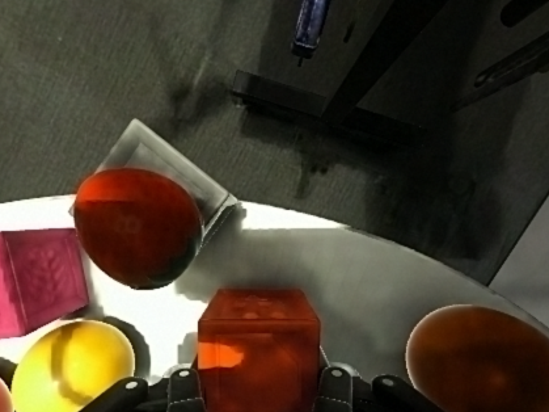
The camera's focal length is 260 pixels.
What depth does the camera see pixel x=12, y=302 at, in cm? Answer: That's 11.4 centimeters.
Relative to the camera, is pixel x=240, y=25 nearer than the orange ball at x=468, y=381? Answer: No.
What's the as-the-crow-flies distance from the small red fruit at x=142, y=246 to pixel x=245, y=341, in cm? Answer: ~6.1 centimeters
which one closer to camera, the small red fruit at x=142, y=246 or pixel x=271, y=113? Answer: The small red fruit at x=142, y=246 is closest.
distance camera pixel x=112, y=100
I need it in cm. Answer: Depth: 90.2 centimeters.
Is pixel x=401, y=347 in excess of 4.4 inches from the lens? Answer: Yes.
